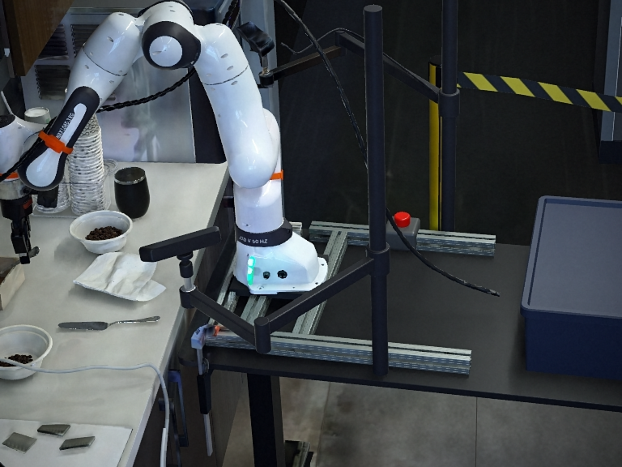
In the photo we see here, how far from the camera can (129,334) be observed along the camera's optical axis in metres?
3.138

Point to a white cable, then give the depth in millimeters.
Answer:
(23, 366), 2935 millimeters

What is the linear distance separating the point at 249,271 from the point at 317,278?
16.4cm

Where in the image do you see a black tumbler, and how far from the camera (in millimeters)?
(137, 189), 3513 millimeters

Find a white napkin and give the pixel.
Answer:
(139,286)

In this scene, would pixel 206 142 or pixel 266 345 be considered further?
pixel 206 142

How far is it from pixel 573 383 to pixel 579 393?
0.037 meters

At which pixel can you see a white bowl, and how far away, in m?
(100, 217), 3.497 m

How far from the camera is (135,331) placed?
3147 millimetres

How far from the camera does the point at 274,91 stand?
4.310 m

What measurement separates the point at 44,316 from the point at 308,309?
2.479 feet

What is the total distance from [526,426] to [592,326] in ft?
4.176

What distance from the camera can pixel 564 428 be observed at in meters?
4.124

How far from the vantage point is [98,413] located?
114.23 inches

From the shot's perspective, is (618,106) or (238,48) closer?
(238,48)

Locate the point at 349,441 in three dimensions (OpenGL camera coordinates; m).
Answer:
(0.113, -0.608, -4.116)

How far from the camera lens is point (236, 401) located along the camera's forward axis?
13.447 feet

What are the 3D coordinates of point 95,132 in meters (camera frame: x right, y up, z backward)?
(-0.532, 0.250, -3.479)

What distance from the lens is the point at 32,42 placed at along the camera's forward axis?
9.597 feet

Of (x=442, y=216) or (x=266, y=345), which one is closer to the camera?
(x=266, y=345)

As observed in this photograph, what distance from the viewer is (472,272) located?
3374 mm
